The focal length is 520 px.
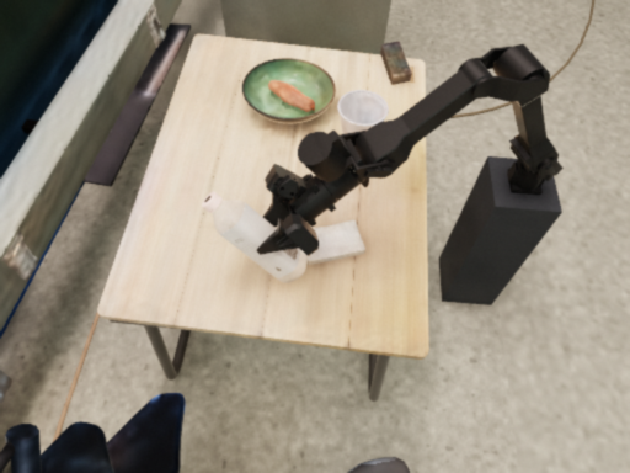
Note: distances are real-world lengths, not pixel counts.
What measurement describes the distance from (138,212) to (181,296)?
213mm

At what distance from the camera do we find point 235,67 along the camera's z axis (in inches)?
50.20

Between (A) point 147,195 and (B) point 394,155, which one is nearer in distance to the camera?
(B) point 394,155

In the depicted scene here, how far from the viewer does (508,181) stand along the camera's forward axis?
1.099 metres

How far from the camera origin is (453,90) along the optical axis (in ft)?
2.515

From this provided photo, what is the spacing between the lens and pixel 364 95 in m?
1.079

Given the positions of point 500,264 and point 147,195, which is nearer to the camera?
point 147,195

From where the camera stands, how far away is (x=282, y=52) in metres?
1.313

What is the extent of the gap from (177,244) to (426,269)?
1.571ft

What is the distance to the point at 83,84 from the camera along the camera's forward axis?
1258 mm

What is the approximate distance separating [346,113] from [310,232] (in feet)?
1.316

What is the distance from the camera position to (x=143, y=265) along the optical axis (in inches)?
37.93

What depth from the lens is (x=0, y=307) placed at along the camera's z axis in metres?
1.012

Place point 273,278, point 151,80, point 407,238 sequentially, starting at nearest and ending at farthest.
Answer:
1. point 273,278
2. point 407,238
3. point 151,80

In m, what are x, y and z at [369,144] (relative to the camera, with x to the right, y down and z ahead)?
(0.086, -0.144, 0.811)

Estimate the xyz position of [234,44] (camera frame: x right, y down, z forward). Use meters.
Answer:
(-0.207, -0.490, 1.321)

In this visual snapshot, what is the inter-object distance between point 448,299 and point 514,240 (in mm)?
327
